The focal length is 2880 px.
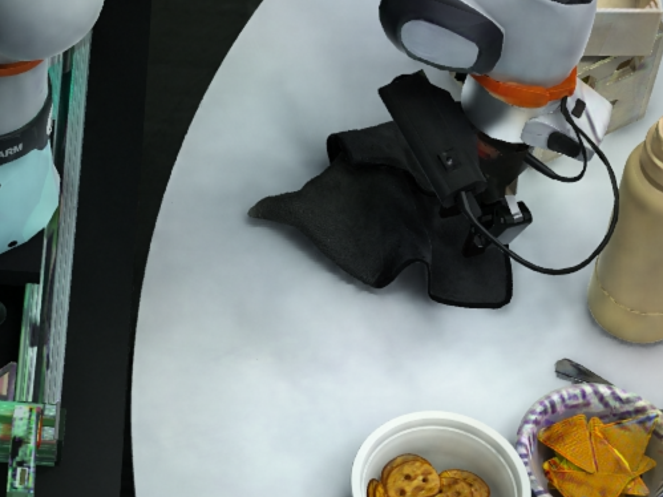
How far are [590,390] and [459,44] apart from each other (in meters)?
0.352

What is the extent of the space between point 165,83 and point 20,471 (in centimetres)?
150.3

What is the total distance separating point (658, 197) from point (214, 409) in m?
0.434

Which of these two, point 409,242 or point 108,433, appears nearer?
point 108,433

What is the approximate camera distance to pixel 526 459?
250.8 cm

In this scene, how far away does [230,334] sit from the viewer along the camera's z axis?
260.3cm

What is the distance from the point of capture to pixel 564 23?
2396mm

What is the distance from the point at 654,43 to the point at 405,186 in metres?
0.274

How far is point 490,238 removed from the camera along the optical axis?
8.039 feet

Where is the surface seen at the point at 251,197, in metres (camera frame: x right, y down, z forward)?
(-0.075, -0.048, 2.702)

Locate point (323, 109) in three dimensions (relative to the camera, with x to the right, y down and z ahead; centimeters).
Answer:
(-0.8, -13.4, 277.6)

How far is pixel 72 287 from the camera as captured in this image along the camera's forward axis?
2500 mm

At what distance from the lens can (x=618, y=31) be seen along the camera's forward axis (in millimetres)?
2638

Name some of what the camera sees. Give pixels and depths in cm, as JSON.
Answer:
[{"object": "corn chip", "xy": [626, 437], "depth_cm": 254.7}, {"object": "round brown snack", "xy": [465, 488], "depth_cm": 249.0}, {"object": "tan water bottle", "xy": [625, 295], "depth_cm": 259.3}]

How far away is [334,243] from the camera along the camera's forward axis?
103.71 inches

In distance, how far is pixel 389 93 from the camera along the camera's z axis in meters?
2.522

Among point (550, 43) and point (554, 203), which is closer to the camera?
point (550, 43)

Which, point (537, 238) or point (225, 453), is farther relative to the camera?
point (537, 238)
